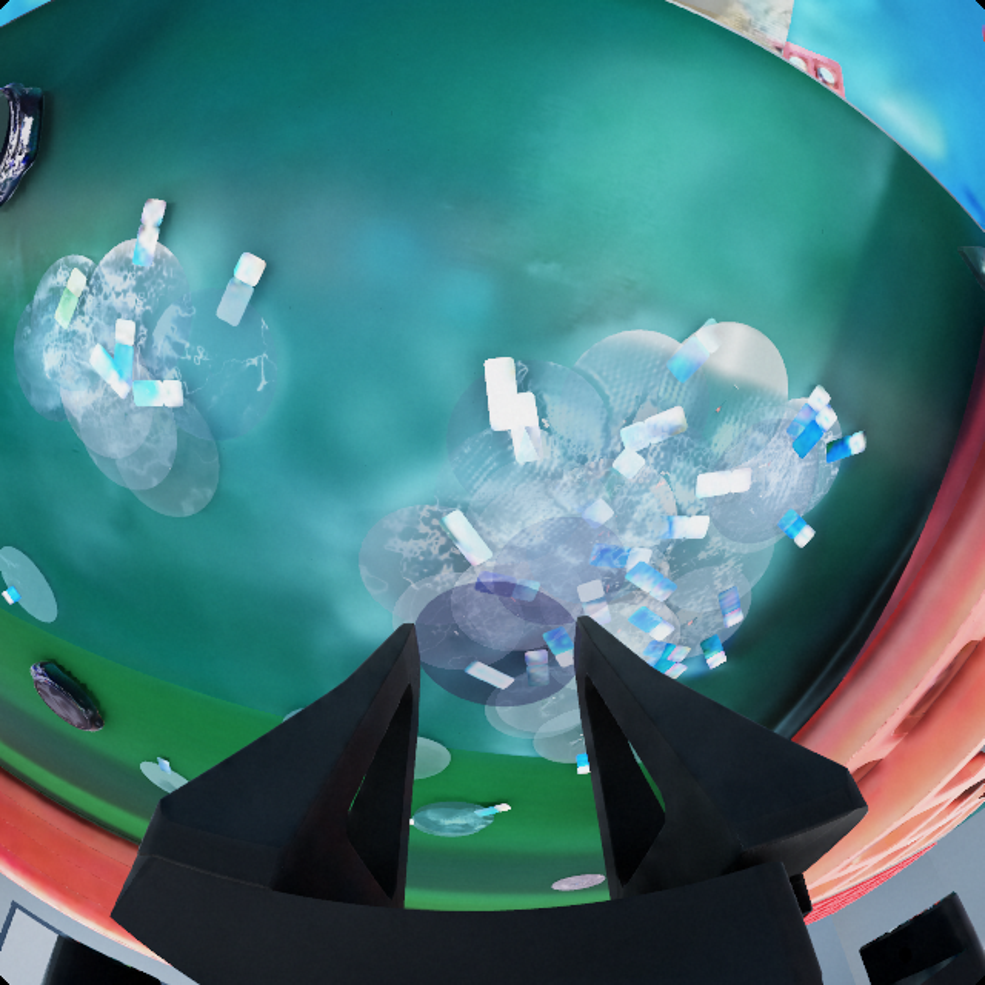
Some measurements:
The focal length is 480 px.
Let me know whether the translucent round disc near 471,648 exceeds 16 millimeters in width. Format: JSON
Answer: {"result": true}
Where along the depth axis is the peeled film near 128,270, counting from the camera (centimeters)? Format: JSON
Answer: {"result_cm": 9.7}
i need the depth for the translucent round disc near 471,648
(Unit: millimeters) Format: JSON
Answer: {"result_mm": 109}
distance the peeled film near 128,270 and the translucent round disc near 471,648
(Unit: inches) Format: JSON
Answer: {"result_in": 5.6}
